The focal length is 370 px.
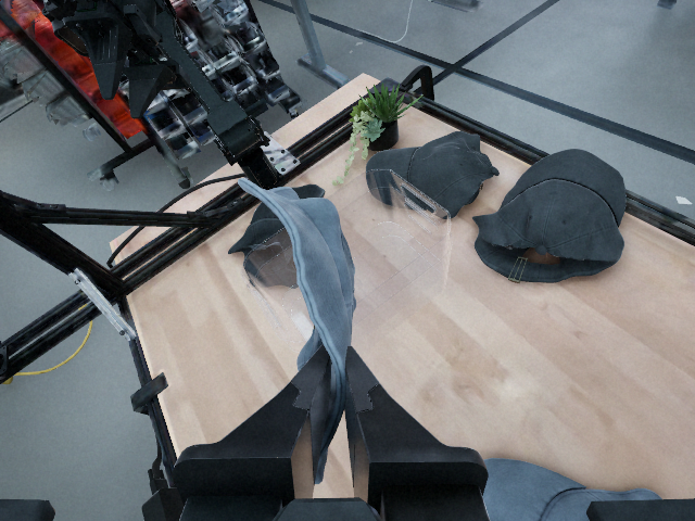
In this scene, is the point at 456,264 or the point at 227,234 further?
the point at 227,234

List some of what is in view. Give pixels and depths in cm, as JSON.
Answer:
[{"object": "small green plant", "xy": [376, 137], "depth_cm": 69.4}, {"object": "blue grey hat", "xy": [317, 225], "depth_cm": 22.6}]

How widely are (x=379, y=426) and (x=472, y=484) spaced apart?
1.02 inches

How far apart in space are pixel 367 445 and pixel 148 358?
2.091 ft

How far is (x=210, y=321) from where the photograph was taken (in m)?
0.626

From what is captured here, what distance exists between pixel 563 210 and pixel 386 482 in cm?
49.6

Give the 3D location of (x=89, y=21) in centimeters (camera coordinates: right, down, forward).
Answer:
(-25.9, -24.0, 36.9)

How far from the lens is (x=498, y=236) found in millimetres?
529

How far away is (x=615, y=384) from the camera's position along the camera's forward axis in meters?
0.420

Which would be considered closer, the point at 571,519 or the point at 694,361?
the point at 571,519

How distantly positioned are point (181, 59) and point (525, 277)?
2.239 ft

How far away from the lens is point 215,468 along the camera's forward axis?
88mm

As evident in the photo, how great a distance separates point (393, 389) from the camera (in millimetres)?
483

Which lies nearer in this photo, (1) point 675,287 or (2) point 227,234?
(1) point 675,287

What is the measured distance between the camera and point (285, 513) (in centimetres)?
7.1

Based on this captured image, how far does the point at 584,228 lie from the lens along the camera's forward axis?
479 millimetres

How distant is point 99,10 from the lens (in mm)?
367

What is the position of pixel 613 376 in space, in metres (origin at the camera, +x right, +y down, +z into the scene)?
(0.307, 0.134, 0.425)
